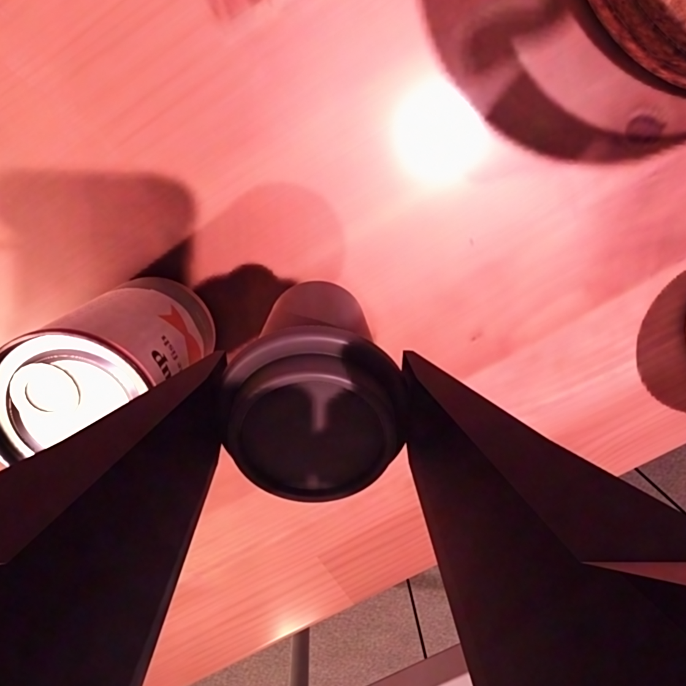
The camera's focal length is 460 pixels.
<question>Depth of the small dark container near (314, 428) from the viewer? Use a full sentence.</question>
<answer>From the viewpoint of this photo, the small dark container near (314, 428) is 8.0 centimetres away.</answer>
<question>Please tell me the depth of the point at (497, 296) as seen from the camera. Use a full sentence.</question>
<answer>Relative to the camera, the point at (497, 296) sits at a depth of 22.1 centimetres.</answer>
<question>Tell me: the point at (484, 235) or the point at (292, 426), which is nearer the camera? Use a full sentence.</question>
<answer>The nearer to the camera, of the point at (484, 235) and the point at (292, 426), is the point at (292, 426).</answer>
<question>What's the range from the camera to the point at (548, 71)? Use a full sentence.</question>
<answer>The point at (548, 71) is at a depth of 19.0 centimetres.</answer>
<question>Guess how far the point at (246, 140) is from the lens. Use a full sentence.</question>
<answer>The z-distance from the camera to the point at (246, 140) is 19.2 centimetres.</answer>
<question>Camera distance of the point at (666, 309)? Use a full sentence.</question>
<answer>From the lens, the point at (666, 309) is about 22.8 centimetres away.</answer>
